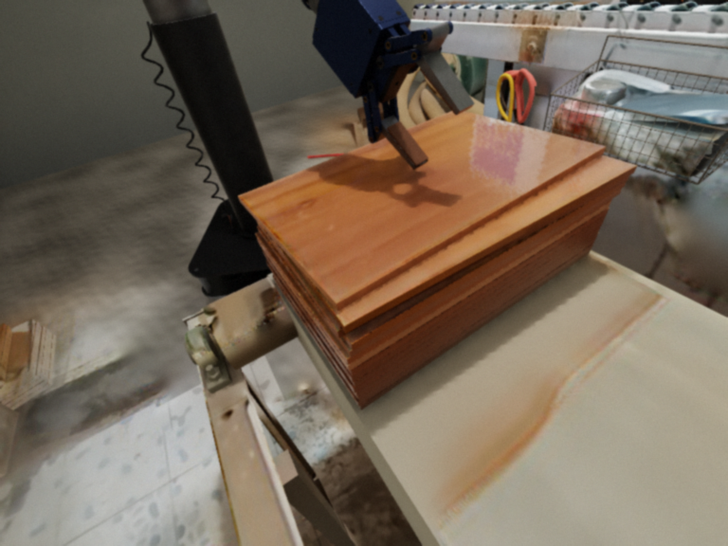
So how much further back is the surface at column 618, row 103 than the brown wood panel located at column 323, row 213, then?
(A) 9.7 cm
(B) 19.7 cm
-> B
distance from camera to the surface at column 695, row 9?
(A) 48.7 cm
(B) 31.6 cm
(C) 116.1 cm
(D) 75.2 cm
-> A
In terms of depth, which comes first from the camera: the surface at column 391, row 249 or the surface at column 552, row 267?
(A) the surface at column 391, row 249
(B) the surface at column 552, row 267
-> A
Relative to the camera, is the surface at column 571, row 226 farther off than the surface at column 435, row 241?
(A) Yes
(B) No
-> A
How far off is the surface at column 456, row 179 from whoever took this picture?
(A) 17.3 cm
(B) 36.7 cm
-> B
